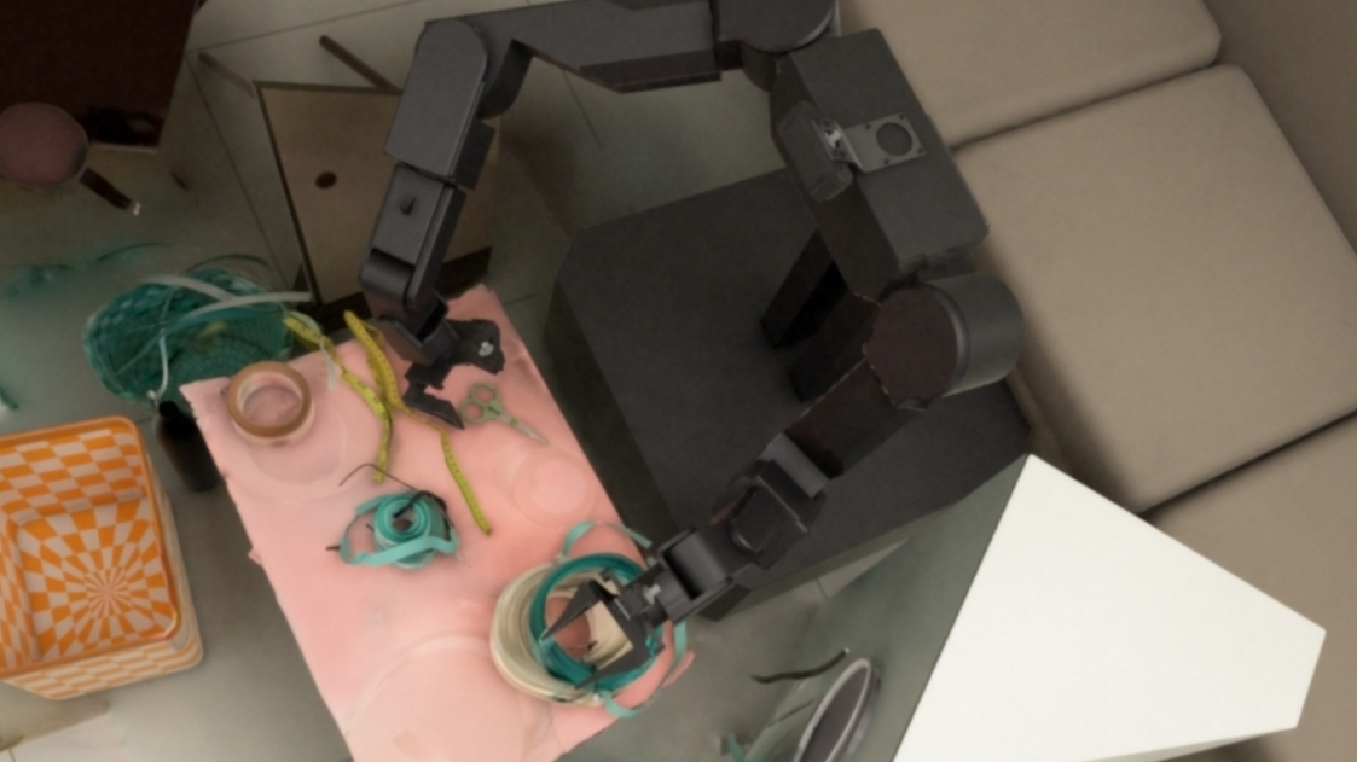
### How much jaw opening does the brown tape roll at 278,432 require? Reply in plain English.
I'd say 0.3 ft.

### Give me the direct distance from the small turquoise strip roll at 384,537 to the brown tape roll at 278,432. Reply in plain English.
They're about 0.6 ft apart.

